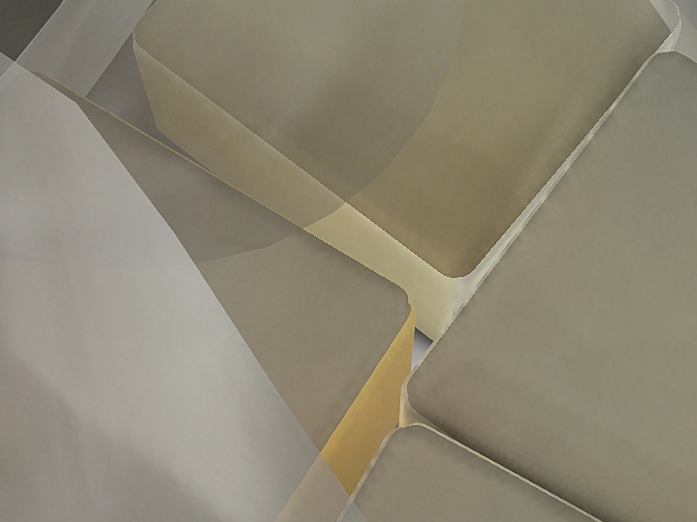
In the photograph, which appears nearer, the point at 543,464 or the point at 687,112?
the point at 543,464

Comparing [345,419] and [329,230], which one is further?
[329,230]

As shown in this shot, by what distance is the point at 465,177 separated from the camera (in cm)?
28.3

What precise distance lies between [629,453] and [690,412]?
1.2 centimetres

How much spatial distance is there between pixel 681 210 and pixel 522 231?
26 millimetres

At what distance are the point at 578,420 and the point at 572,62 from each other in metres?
0.076

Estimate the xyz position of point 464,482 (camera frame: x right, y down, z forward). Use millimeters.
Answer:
(17, 33, 233)

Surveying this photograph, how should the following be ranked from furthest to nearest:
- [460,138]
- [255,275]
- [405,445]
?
[460,138] → [255,275] → [405,445]

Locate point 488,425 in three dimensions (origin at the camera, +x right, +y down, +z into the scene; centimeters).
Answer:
(2.2, 2.6, 24.6)

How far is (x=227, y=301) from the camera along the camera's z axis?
25.4cm

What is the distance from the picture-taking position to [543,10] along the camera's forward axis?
295 millimetres

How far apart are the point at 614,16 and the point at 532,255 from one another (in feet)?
0.204

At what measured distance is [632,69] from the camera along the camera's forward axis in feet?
0.953

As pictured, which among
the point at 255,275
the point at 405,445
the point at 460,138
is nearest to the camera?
the point at 405,445

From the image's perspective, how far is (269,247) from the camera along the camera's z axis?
257 mm

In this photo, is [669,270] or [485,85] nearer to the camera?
[669,270]

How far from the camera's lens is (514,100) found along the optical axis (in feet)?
0.946

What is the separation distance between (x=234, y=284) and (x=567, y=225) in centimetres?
5.5

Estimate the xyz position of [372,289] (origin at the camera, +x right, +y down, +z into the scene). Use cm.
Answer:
(0.4, 0.5, 25.4)

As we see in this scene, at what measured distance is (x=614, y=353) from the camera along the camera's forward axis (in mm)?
250

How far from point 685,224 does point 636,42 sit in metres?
0.049

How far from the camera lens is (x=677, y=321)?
25.1 cm

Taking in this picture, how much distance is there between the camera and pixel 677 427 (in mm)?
245
